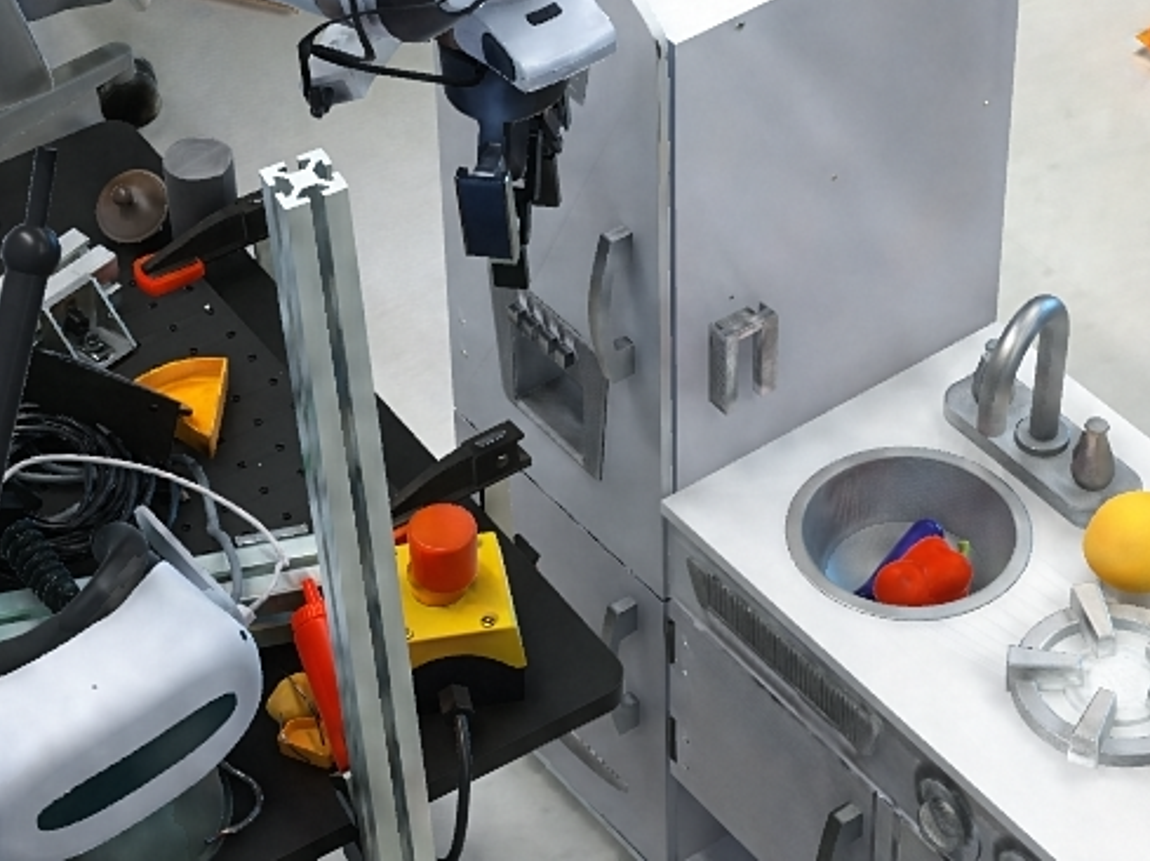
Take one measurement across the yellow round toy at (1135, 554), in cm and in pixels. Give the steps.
Physical size ≈ 6.4 cm
Endpoints: (1135, 492), (1135, 592)
Apparent size = 592 - 492 = 100 px
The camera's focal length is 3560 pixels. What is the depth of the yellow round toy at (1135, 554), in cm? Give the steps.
Distance = focal length × physical size / apparent size = 3560 × 6.4 / 100 = 227.8 cm
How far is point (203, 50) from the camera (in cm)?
357.6
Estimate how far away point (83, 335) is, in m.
2.130
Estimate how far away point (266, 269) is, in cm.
221.1
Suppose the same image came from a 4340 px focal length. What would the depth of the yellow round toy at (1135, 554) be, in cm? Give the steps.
Distance = focal length × physical size / apparent size = 4340 × 6.4 / 100 = 277.8 cm
